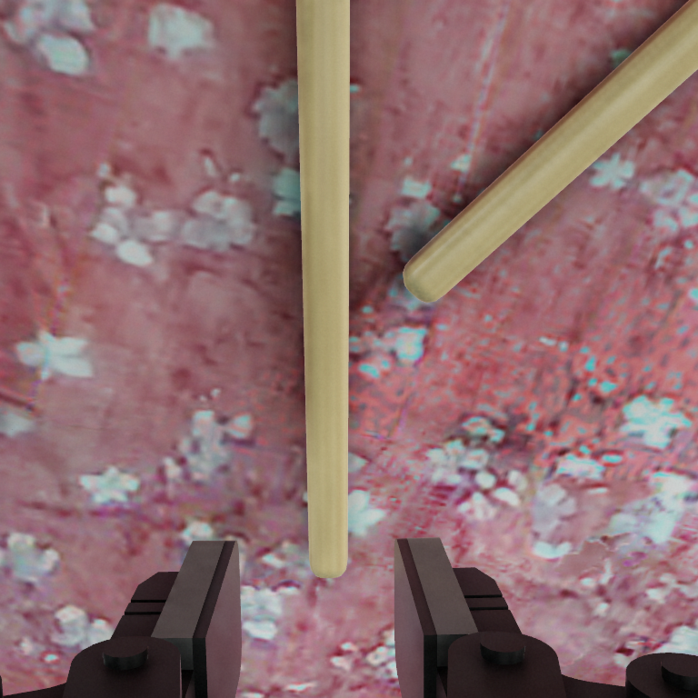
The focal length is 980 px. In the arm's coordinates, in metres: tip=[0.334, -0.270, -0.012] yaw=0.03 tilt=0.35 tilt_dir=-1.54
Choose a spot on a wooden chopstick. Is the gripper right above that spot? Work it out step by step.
Wooden chopstick: at (329, 532)
Where the gripper would land: (317, 527)
Offset right in the image ≈ 0.002 m
Offset up in the image ≈ -0.001 m
Image right, in the arm's axes = (cos(yaw), sin(yaw)) = (cos(0.03), sin(0.03)) = (1.000, 0.030)
Image up, in the arm's axes = (-sin(yaw), cos(yaw)) = (-0.030, 1.000)
Move = offset right × image right + offset up × image up = 0.002 × (1.000, 0.030) + (-0.001) × (-0.030, 1.000) = (0.002, -0.001) m
Goal = tip + move = (0.334, -0.270) + (0.002, -0.001) = (0.336, -0.271) m
Length of the move = √(0.002² + (-0.001)²) = 0.002 m
Lined up (within 0.02 m)? 0.002 < 0.02, so yes
